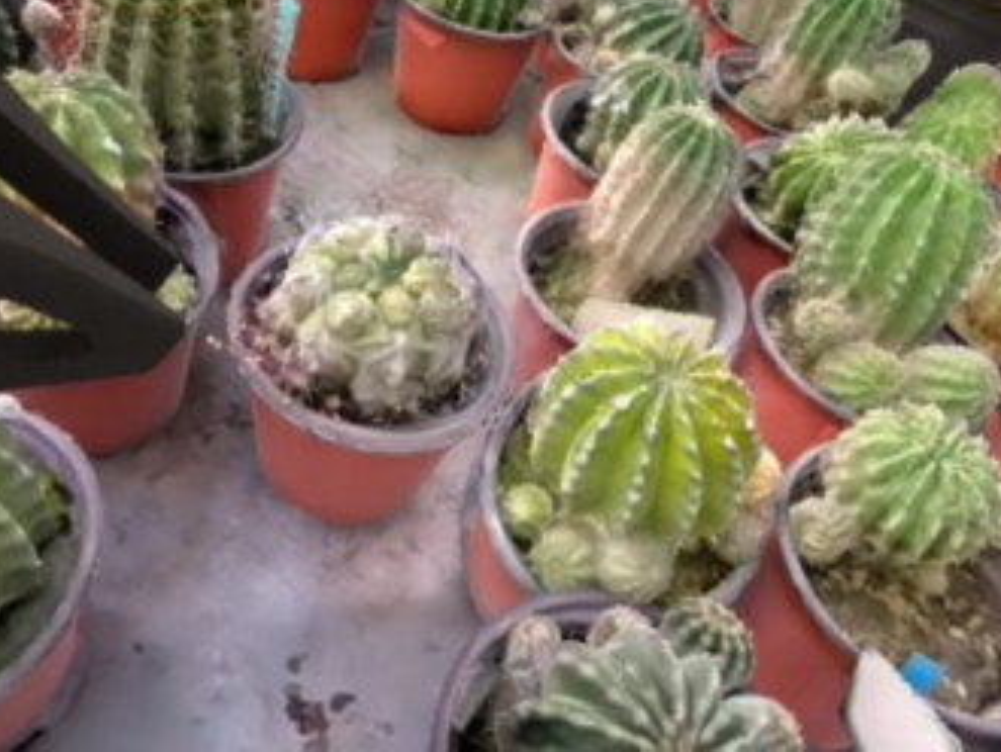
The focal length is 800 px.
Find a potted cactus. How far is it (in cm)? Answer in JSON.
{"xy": [329, 289], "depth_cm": 30.3}
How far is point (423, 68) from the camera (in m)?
0.56
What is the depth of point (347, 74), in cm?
61.1
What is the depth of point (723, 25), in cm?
60.0
